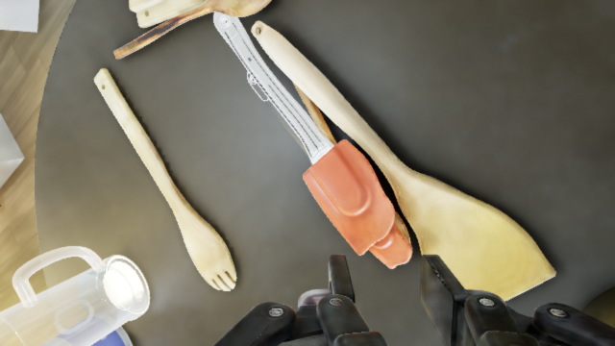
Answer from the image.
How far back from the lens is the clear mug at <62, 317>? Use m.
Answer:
about 0.431 metres
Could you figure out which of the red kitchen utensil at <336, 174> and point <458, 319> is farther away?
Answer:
the red kitchen utensil at <336, 174>
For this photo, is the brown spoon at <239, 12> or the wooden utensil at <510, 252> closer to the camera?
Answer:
the wooden utensil
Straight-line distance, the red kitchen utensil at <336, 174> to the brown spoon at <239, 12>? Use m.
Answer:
about 0.166 metres
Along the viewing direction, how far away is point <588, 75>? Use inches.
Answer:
about 10.0 inches
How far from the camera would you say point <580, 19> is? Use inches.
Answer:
about 9.8 inches
